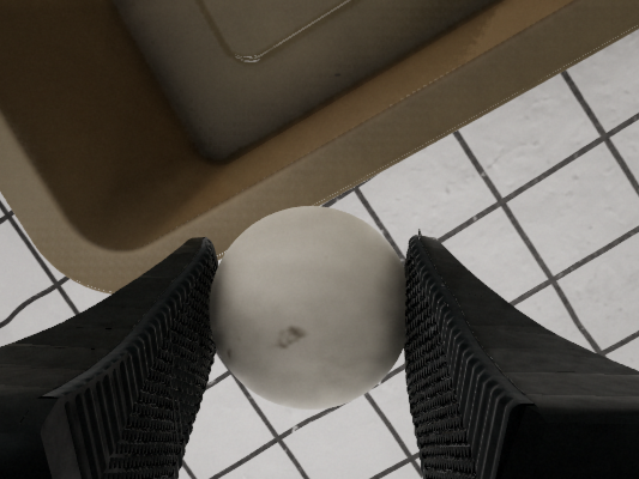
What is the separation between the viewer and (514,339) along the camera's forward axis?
7.6 cm

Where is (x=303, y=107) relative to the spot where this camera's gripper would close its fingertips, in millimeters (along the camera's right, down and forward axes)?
(-5, -64, 127)

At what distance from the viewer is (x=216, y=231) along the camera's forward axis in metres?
0.177

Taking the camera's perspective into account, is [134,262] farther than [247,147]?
No

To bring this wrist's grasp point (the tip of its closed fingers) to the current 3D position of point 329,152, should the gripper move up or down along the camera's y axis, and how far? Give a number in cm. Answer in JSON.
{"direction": "up", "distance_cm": 3.2}

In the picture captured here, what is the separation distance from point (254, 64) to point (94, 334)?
194mm

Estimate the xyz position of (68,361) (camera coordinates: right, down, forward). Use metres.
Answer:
(-0.030, 0.014, 0.072)

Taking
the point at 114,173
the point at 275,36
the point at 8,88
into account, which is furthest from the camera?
the point at 275,36

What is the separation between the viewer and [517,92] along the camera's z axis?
0.156 meters

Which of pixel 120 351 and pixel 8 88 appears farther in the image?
pixel 8 88

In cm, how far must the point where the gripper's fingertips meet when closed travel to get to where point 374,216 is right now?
13.5

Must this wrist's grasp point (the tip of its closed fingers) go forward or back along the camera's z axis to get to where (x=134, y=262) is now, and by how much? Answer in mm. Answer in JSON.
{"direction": "forward", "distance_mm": 55}

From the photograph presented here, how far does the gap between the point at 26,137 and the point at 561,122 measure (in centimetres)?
19.6

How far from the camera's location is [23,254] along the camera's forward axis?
0.289 m

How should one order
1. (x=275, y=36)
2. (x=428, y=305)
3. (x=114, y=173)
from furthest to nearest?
(x=275, y=36) → (x=114, y=173) → (x=428, y=305)

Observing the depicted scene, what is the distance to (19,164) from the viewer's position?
0.606ft

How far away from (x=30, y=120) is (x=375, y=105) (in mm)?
108

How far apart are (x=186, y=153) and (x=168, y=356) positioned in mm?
174

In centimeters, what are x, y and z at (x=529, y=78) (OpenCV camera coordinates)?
(5.5, -4.2, 15.5)

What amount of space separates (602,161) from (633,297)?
0.192 ft

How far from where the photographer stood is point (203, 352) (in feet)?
0.374

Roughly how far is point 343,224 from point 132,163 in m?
0.138

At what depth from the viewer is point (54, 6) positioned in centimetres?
22.7

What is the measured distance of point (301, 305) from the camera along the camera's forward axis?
100 mm

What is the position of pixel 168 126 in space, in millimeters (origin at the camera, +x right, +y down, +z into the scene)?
(-63, -47, 254)

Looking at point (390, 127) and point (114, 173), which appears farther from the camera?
point (114, 173)

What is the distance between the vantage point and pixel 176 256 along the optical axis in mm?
112
